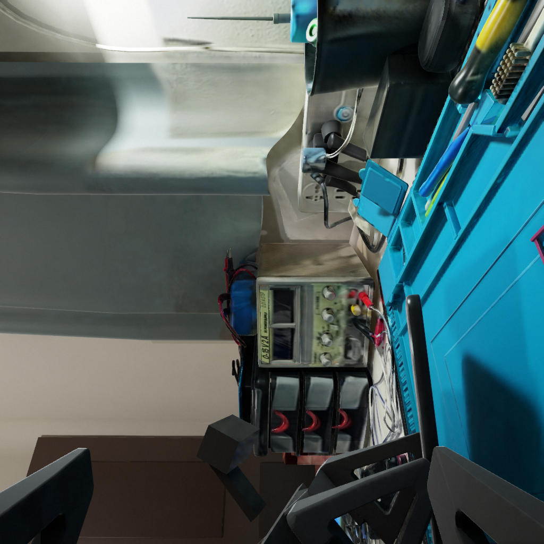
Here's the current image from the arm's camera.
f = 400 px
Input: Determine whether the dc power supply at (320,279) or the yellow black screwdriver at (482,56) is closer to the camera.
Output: the yellow black screwdriver
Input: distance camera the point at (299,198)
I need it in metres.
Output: roughly 0.588 metres
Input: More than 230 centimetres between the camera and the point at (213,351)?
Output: no
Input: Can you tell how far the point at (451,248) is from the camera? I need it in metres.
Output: roughly 0.302 metres
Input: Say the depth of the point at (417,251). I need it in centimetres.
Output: roughly 36.3 centimetres
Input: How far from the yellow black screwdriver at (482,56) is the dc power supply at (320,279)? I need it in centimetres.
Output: roughly 32.6 centimetres
